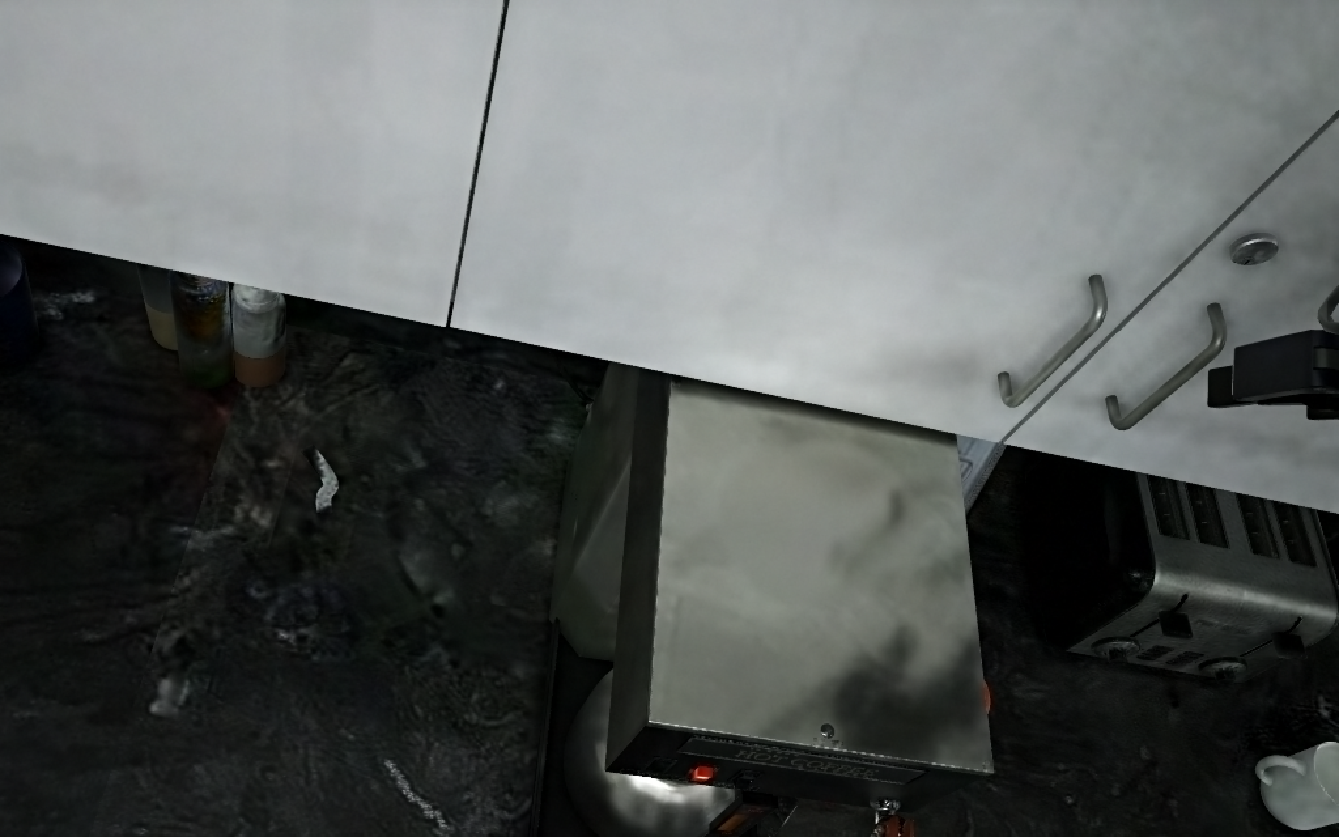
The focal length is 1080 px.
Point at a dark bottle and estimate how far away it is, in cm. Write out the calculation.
Location: (200, 321)
Edge pixels: (175, 330), (231, 325)
Span in the image = √((231 - 175)² + (330 - 325)²) = 56 px
Actual span ≈ 5.3 cm
Depth = focal length × actual span / span in the image = 1080 × 5.3 / 56 = 102.2 cm
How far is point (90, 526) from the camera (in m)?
1.029
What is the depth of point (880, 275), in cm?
64.2
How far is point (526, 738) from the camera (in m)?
1.035
